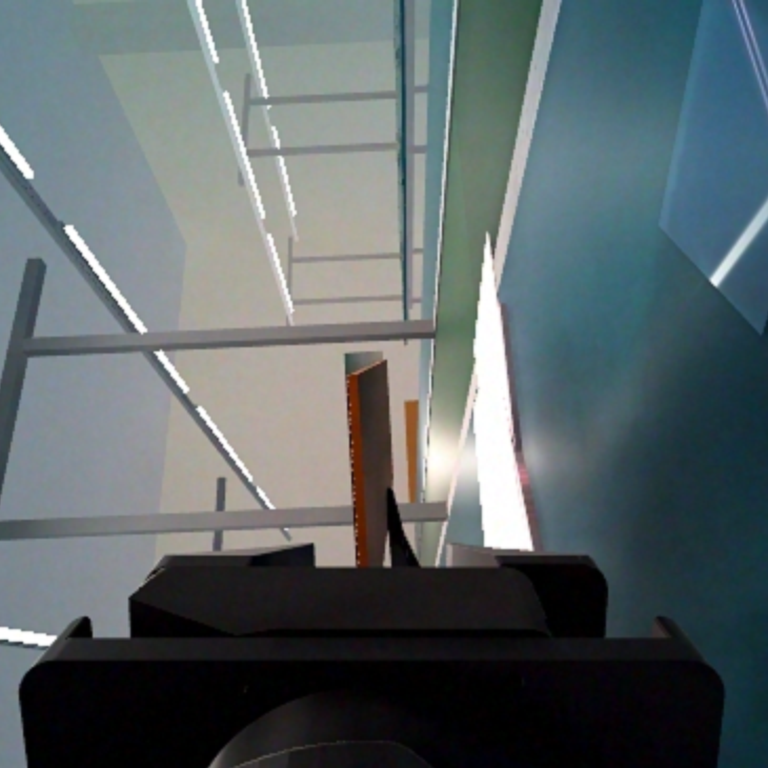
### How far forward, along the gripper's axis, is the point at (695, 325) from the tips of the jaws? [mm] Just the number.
70

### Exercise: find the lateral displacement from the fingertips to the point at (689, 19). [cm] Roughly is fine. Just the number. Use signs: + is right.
11

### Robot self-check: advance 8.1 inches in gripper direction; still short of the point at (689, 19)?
no

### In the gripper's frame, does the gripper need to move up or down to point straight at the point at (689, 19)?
up

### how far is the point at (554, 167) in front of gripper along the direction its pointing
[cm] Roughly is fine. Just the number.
30

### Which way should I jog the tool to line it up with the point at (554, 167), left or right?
right

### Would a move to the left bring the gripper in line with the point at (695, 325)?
no

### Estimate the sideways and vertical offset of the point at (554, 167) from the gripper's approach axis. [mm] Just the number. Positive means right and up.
113, 148

